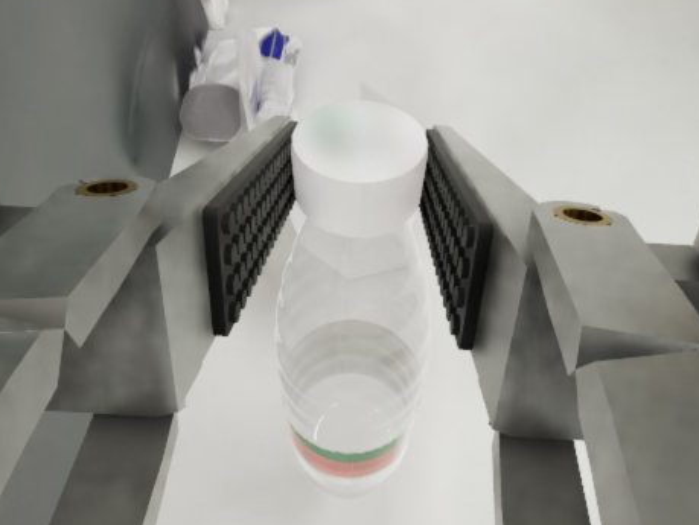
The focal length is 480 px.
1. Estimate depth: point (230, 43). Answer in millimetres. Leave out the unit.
475
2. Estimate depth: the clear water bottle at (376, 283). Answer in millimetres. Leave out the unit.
132
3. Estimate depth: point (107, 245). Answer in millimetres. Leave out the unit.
39
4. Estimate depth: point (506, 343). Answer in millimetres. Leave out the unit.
54
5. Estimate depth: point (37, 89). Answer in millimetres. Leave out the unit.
278
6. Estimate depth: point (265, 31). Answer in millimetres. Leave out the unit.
459
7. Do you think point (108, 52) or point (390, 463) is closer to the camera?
point (390, 463)
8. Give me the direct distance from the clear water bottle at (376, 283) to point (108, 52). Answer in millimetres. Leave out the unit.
313
